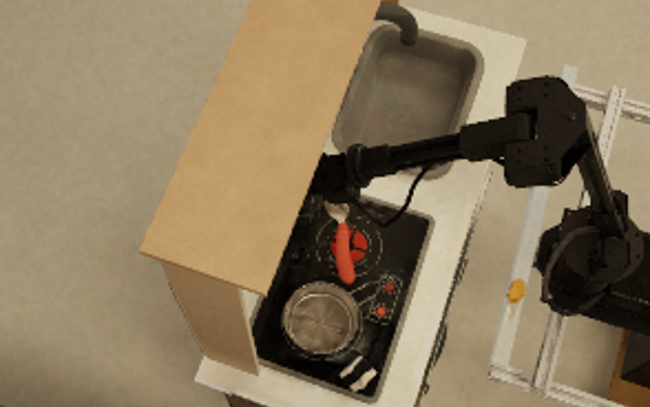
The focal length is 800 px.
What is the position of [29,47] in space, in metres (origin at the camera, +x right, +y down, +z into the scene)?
(-0.767, -0.406, 2.057)

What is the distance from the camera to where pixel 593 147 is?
777mm

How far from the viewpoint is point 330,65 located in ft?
2.405

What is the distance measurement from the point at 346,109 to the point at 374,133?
88 mm

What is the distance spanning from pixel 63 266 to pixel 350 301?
3.243ft

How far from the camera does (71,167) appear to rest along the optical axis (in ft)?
6.296

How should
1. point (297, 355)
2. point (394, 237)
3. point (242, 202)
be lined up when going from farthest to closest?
point (394, 237), point (297, 355), point (242, 202)

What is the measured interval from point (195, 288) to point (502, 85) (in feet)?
2.200

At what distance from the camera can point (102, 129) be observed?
1.964 metres

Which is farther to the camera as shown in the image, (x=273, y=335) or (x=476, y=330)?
(x=476, y=330)

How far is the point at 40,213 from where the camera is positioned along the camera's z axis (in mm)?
1867

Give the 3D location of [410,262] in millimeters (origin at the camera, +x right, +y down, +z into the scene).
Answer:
(116, 81, 1114)

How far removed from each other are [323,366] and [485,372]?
0.789 m

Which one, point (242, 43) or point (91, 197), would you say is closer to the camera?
point (242, 43)

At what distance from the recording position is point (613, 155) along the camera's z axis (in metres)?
1.967

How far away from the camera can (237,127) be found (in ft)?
2.313

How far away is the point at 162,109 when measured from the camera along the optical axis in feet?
6.530
